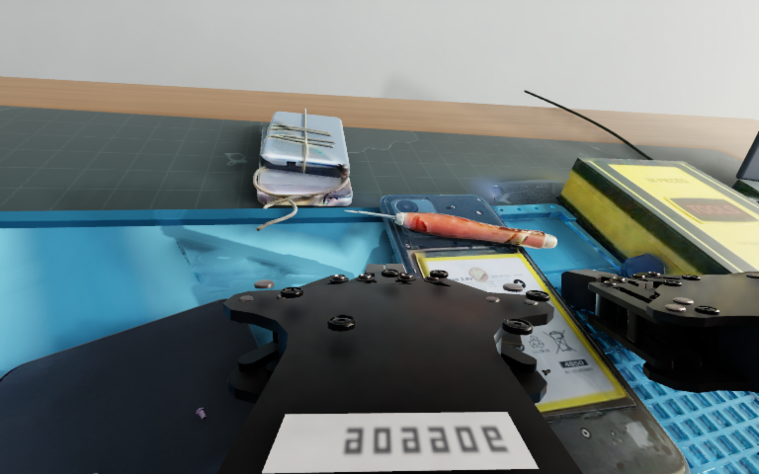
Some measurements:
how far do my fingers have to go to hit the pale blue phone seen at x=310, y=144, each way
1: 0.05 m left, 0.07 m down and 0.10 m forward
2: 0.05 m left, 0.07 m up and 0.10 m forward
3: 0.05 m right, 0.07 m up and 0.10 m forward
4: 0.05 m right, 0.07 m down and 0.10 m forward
2: 0.05 m left, 0.07 m up and 0.10 m forward

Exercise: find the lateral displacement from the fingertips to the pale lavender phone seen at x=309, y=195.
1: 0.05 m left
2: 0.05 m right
1: 0.05 m left

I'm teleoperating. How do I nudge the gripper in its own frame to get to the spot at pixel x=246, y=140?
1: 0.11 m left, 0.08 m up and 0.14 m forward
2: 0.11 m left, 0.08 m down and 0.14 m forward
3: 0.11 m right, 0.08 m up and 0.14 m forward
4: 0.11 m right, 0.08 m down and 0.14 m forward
1: 0.11 m left, 0.08 m up and 0.14 m forward

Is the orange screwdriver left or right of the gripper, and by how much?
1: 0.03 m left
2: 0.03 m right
2: 0.03 m right

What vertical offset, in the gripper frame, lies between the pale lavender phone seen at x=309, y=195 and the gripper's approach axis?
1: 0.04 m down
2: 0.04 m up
2: 0.04 m up

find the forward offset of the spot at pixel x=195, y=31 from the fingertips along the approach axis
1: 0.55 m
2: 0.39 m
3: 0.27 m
3: 0.27 m

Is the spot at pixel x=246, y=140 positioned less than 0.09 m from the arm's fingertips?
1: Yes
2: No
2: No

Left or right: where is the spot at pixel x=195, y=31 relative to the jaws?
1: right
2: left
2: left

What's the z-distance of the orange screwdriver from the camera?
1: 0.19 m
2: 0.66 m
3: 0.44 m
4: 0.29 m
1: 0.19 m

